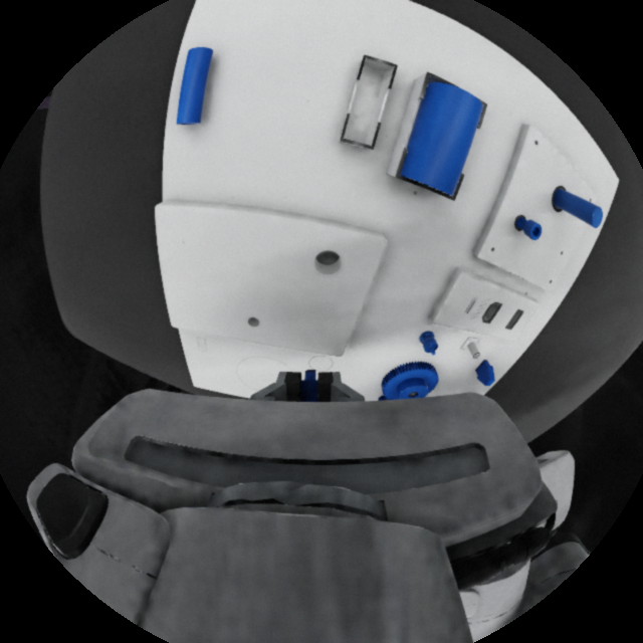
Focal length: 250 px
Prompt: What's the depth of the point at (x=157, y=315) in this frame? (in cm) Digits only.
Response: 20.3

Prompt: closer one? the large blue disc gear at (x=393, y=381) / the large blue battery cylinder at (x=439, y=129)
Response: large blue battery cylinder

Prompt: the depth at the point at (x=194, y=440)? (in cm) Digits only.
Response: 8.0

Prompt: I'd like to know how much farther the point at (x=557, y=367) is than the point at (x=240, y=290) from where the camera is. (in cm) Digits only.
Response: 10.7

Prompt: Can you estimate how far the large blue disc gear at (x=393, y=381) is from the thin blue battery cylinder at (x=188, y=114)? (in cm) Digits only.
Response: 27.2

